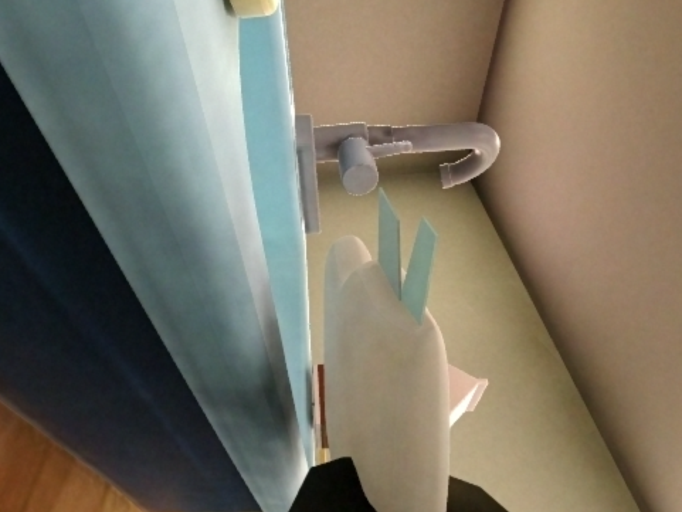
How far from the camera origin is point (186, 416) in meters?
0.12

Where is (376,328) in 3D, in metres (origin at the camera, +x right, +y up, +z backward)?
(0.006, -0.012, -0.068)

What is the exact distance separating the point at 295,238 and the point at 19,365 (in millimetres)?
225

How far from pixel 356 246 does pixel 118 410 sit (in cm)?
8.3

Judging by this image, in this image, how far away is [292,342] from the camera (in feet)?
0.89

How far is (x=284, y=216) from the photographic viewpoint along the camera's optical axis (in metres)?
0.30

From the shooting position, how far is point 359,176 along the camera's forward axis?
0.912ft

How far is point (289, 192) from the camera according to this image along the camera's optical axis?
0.29 m

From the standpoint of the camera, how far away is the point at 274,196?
0.29m

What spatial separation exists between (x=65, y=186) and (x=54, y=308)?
0.112ft

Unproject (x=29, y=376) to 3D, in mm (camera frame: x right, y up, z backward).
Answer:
(-79, -30, -104)

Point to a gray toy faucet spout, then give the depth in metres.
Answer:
[430,136], 0.308 metres

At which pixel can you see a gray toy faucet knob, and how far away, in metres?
[356,177], 0.279 metres

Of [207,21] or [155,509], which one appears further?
[155,509]

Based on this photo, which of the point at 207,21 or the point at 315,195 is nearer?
the point at 207,21

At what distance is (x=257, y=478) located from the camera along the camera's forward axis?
113 millimetres

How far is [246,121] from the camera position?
24.8 centimetres

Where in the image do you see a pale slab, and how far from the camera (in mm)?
(397, 471), 62 mm

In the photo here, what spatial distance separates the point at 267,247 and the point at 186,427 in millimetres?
197

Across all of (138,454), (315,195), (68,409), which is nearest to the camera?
(68,409)
